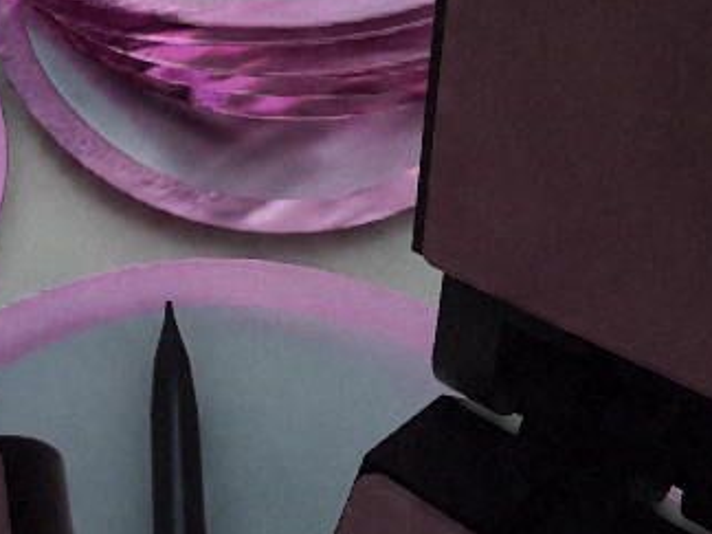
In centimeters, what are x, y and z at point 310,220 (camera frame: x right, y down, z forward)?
(-1.3, -1.3, 31.0)

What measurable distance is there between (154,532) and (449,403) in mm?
86

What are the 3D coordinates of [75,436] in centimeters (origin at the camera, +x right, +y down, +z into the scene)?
(-4.5, 2.7, 17.8)

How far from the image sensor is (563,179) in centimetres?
7.3

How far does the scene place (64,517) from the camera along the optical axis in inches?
3.73

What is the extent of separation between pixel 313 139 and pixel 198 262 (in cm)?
12.9

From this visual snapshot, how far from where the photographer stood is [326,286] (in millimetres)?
205

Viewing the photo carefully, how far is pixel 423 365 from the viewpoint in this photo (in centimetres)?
20.3

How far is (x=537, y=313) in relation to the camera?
0.079 meters

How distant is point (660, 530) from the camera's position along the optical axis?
0.086 metres

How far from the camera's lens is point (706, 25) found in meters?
0.064

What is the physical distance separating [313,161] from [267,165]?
0.044 ft

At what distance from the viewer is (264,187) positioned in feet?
1.021

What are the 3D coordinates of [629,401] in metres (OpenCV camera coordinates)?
(0.020, 0.010, 0.087)

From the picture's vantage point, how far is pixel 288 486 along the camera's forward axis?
185 millimetres
